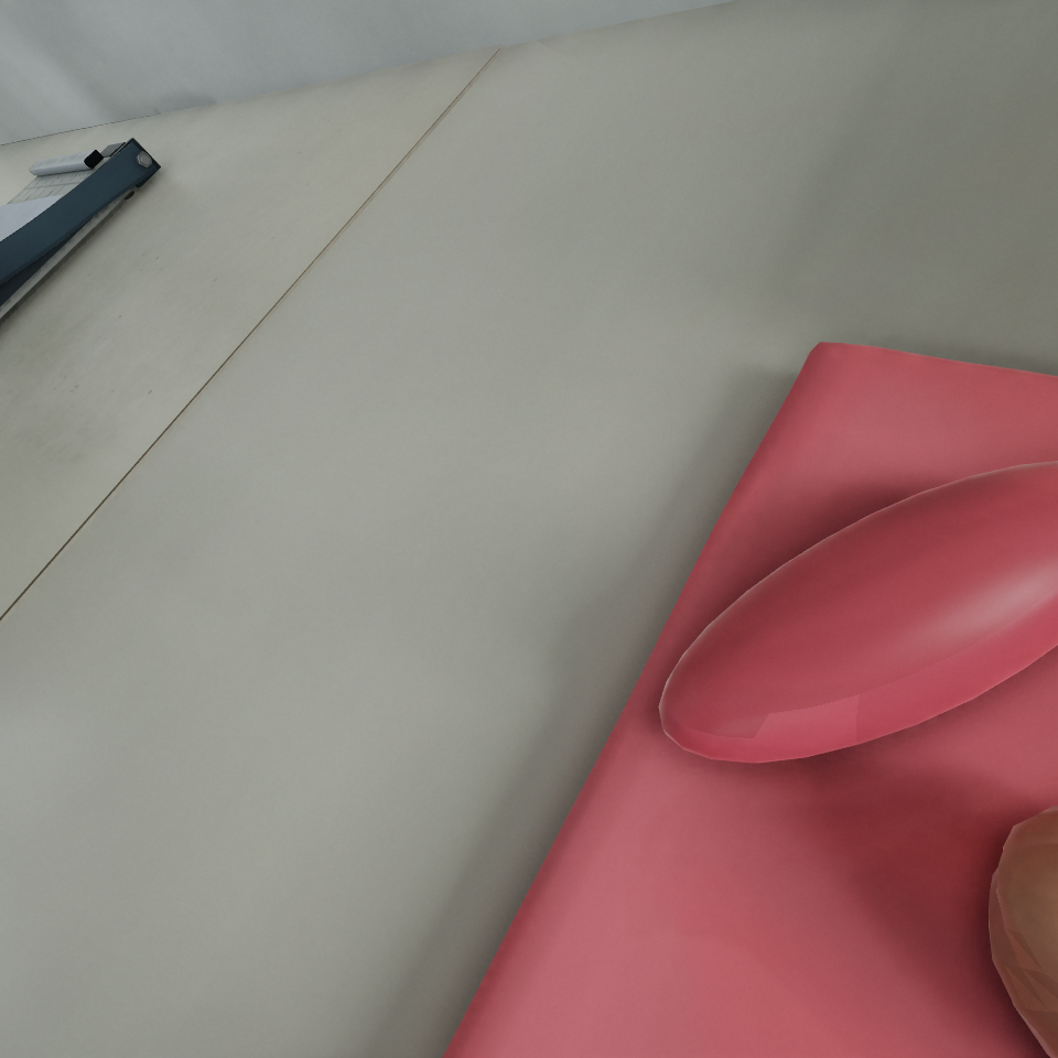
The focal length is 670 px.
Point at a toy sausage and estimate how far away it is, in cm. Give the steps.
Position in the image: (1051, 563)
Endpoints: (861, 519), (955, 707)
Span in pixels = √((955 − 861)² + (707 − 519)²) = 210 px
True span ≈ 3.6 cm
Distance from the camera = focal length × true span / span in pixels = 670 × 3.6 / 210 = 11.5 cm
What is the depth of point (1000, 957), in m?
0.094
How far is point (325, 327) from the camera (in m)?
0.362
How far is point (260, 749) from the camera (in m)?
0.227
